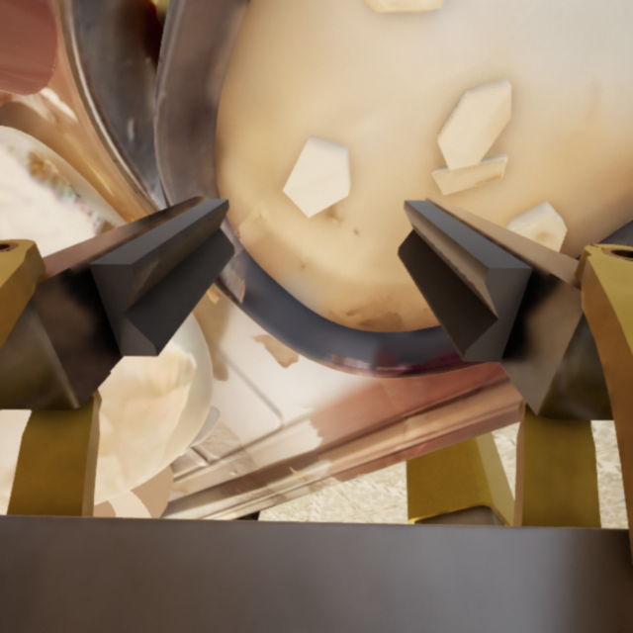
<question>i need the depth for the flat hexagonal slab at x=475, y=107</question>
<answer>The flat hexagonal slab at x=475, y=107 sits about 16.0 centimeters away.</answer>
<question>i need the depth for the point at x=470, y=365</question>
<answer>The point at x=470, y=365 sits about 19.5 centimeters away.</answer>
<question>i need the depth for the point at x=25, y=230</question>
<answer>The point at x=25, y=230 sits about 18.0 centimeters away.</answer>
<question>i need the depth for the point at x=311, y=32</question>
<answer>The point at x=311, y=32 sits about 17.3 centimeters away.</answer>
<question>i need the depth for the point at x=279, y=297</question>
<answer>The point at x=279, y=297 sits about 23.5 centimeters away.</answer>
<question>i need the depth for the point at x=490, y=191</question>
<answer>The point at x=490, y=191 sits about 18.7 centimeters away.</answer>
